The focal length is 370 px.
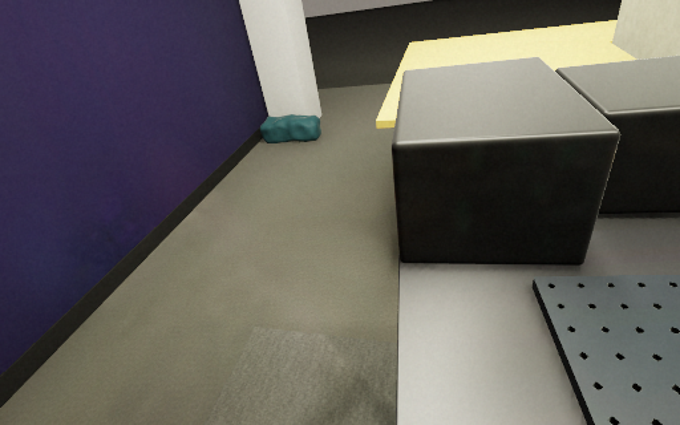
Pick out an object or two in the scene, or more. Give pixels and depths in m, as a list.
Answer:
- black box (510, 181): 0.347 m

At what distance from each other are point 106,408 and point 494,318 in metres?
1.535

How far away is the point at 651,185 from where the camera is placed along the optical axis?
417 mm

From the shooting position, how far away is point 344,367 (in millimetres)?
1353

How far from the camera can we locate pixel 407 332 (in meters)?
0.353

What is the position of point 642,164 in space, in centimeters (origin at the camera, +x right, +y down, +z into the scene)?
(32.7, -5.2, 40.5)

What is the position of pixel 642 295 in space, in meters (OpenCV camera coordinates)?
(0.270, 0.074, 0.335)

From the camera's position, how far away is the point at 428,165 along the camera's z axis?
0.353 metres

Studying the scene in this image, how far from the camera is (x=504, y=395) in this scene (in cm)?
29.2

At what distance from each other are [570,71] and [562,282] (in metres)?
0.309

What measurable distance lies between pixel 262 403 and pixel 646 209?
124.2cm

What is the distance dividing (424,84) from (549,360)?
0.346 metres

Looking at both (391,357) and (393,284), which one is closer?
(391,357)

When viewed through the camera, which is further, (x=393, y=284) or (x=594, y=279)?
(x=393, y=284)

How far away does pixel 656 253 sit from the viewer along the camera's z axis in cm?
39.1

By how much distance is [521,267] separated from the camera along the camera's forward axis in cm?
40.1

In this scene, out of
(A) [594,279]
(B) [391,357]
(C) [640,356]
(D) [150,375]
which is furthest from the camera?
(D) [150,375]

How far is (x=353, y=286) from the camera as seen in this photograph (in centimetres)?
168.2
